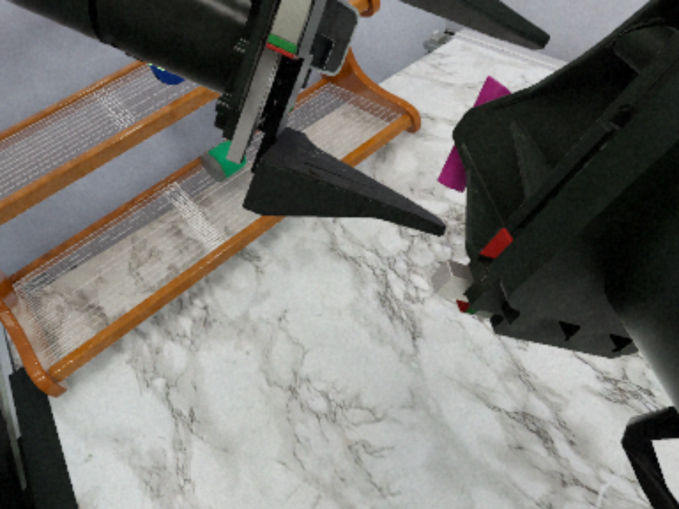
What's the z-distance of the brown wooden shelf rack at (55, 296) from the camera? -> approximately 52.0 cm
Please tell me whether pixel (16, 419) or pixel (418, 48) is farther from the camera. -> pixel (418, 48)
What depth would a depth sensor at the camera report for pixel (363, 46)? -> approximately 71.8 cm
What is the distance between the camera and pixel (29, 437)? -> approximately 44.4 cm
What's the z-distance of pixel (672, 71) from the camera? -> approximately 8.5 cm
